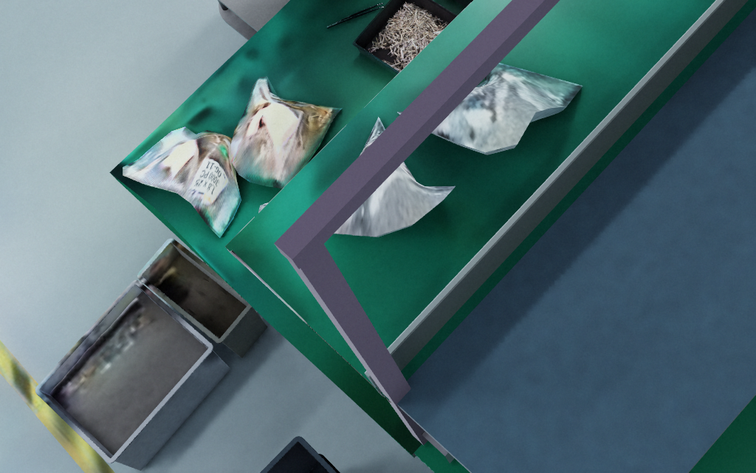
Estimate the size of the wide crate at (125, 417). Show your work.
True span ≈ 38.2 cm
Opposite edges: (81, 436), (186, 321)
Span in the image = sqrt((186 - 81)^2 + (436 - 321)^2) = 156 px
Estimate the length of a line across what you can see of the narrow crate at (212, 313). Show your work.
True span ≈ 35.3 cm
Opposite edges: (152, 255), (256, 340)
Span in the image = sqrt((256 - 152)^2 + (340 - 255)^2) = 134 px
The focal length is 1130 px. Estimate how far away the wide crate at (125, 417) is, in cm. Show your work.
Distance from the camera = focal length * true span / span in the image = 1130 * 38.2 / 156 = 276.7 cm
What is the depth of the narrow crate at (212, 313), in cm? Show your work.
Distance from the camera = focal length * true span / span in the image = 1130 * 35.3 / 134 = 297.7 cm
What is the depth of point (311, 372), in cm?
297.4
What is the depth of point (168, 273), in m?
3.006
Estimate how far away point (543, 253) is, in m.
1.833
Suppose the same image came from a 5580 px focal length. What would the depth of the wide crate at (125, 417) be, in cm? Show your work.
Distance from the camera = focal length * true span / span in the image = 5580 * 38.2 / 156 = 1366.4 cm
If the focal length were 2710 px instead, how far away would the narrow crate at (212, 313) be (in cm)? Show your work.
Distance from the camera = focal length * true span / span in the image = 2710 * 35.3 / 134 = 713.9 cm
